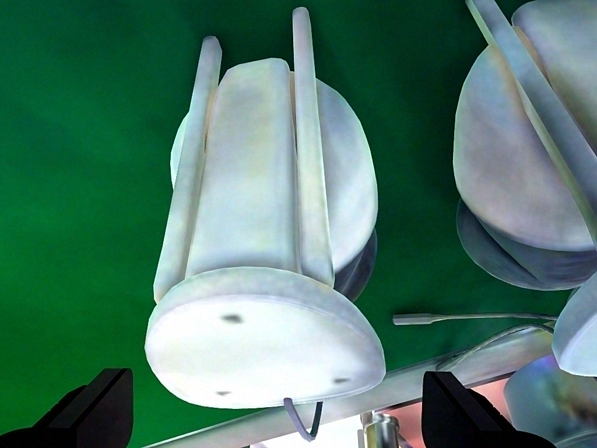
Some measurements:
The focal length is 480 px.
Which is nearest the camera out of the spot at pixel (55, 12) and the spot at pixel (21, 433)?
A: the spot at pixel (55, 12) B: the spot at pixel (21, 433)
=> B
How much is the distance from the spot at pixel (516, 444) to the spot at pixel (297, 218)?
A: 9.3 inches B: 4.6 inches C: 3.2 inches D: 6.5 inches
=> C
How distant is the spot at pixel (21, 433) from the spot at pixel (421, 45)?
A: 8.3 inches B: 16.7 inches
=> A
